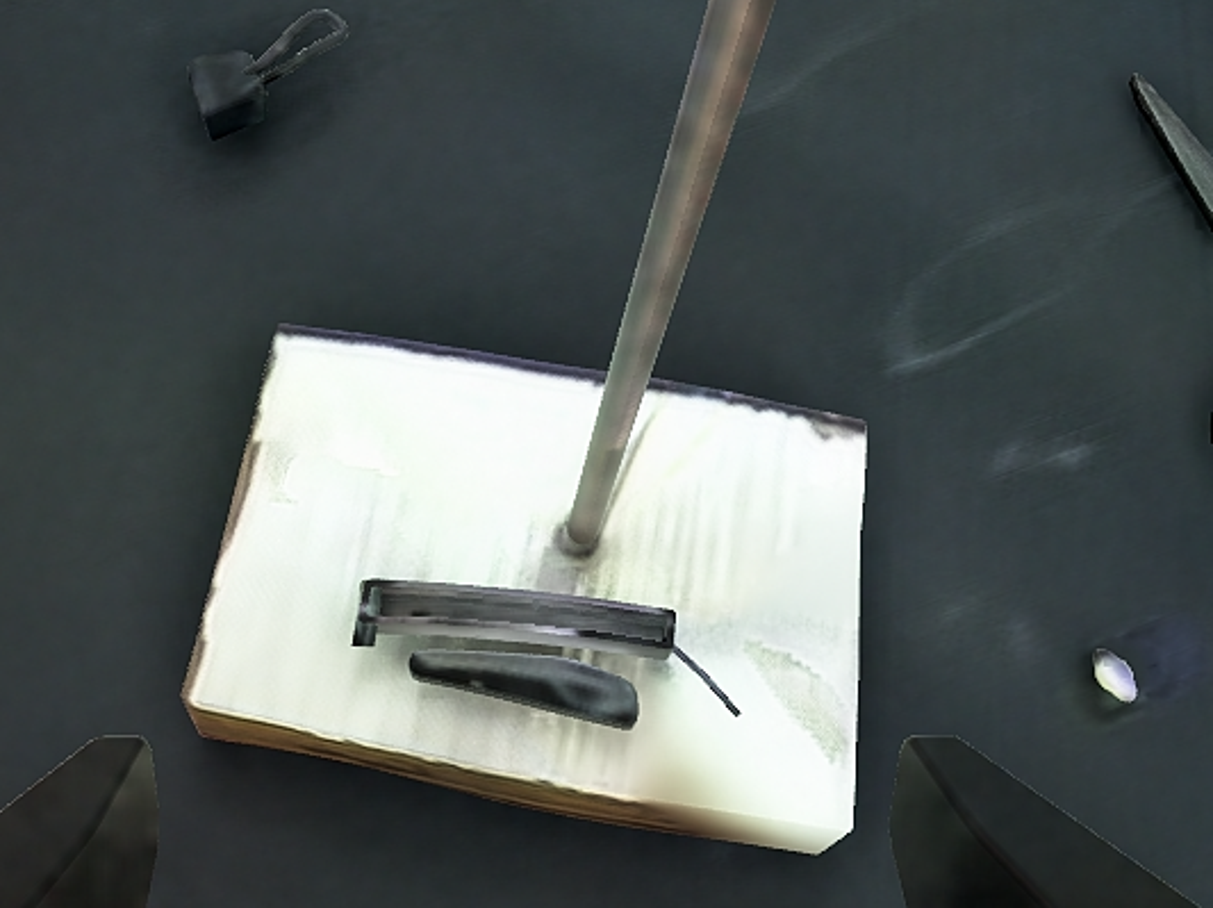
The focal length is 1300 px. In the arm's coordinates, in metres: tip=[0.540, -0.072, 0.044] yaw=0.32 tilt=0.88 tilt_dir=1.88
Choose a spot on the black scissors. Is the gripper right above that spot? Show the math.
Black scissors: pixel (1182, 158)
Where the gripper would land: below the picture
Offset right in the picture ≈ 0.136 m
Offset up in the picture ≈ 0.143 m
Picture right, in the arm's axes = (cos(yaw), sin(yaw)) = (cos(0.32), sin(0.32)) = (0.949, 0.315)
Picture up, in the arm's axes = (-sin(yaw), cos(yaw)) = (-0.315, 0.949)
Move = offset right × picture right + offset up × picture up = 0.136 × (0.949, 0.315) + 0.143 × (-0.315, 0.949) = (0.084, 0.179) m
New position = tip + move = (0.540, -0.072) + (0.084, 0.179) = (0.624, 0.107) m
Length of the move = √(0.084² + 0.179²) = 0.198 m
Lined up (within 0.02 m)? 0.198 ≥ 0.02, so no
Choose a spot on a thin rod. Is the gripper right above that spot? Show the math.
Thin rod: pixel (736, 60)
Where the gripper would land: below the picture
Offset right in the picture ≈ 0.017 m
Offset up in the picture ≈ 0.051 m
Picture right, in the arm's axes = (cos(yaw), sin(yaw)) = (cos(0.32), sin(0.32)) = (0.949, 0.315)
Picture up, in the arm's axes = (-sin(yaw), cos(yaw)) = (-0.315, 0.949)
Move = offset right × picture right + offset up × picture up = 0.017 × (0.949, 0.315) + 0.051 × (-0.315, 0.949) = (0.000, 0.054) m
New position = tip + move = (0.540, -0.072) + (0.000, 0.054) = (0.540, -0.018) m
Length of the move = √(0.000² + 0.054²) = 0.054 m
Lined up (within 0.02 m)? 0.054 ≥ 0.02, so no
